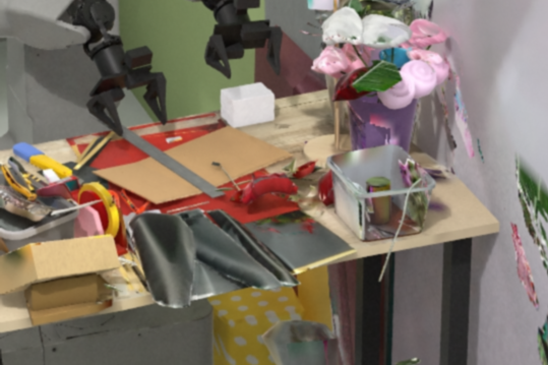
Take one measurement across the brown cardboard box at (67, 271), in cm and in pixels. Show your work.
Real size ≈ 12.6 cm
Edge pixels: (67, 239), (69, 318)
Size in the image = √((69 - 67)² + (318 - 239)²) = 79 px
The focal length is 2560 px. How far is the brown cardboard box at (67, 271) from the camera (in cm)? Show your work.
Distance from the camera = focal length × real size / size in the image = 2560 × 12.6 / 79 = 408.3 cm
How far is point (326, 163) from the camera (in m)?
4.285
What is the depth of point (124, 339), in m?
4.974
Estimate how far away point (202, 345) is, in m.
5.046
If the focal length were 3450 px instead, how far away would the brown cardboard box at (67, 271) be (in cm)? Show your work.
Distance from the camera = focal length × real size / size in the image = 3450 × 12.6 / 79 = 550.3 cm
